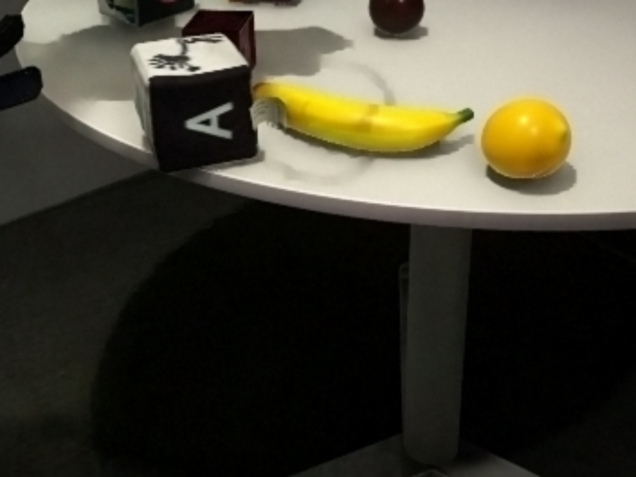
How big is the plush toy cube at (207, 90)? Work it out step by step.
True size ≈ 10.1 cm
Opposite edges: (198, 36), (220, 163)
Size in pixels = √((220 - 198)² + (163 - 36)²) = 129 px
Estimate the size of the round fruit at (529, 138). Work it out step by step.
True size ≈ 5.8 cm
Opposite edges: (481, 138), (571, 138)
Size in pixels = 571 - 481 = 90 px
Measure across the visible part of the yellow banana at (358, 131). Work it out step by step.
True size ≈ 3.5 cm
Opposite edges: (356, 149), (363, 102)
Size in pixels = √((363 - 356)² + (149 - 102)²) = 48 px
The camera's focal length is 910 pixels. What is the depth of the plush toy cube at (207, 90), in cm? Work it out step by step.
Depth = focal length × true size / size in pixels = 910 × 10.1 / 129 = 71.2 cm
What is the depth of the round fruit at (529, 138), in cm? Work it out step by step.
Depth = focal length × true size / size in pixels = 910 × 5.8 / 90 = 58.6 cm
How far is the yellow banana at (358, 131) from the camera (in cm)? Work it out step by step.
Depth = focal length × true size / size in pixels = 910 × 3.5 / 48 = 66.4 cm
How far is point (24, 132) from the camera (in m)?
1.964
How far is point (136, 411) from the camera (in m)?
1.475
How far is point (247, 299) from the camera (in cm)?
171.9
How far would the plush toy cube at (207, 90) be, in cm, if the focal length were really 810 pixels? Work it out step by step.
Depth = focal length × true size / size in pixels = 810 × 10.1 / 129 = 63.4 cm
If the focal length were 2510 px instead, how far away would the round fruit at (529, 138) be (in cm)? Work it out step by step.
Depth = focal length × true size / size in pixels = 2510 × 5.8 / 90 = 161.8 cm
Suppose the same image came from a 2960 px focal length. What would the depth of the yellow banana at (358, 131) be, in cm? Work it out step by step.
Depth = focal length × true size / size in pixels = 2960 × 3.5 / 48 = 215.8 cm
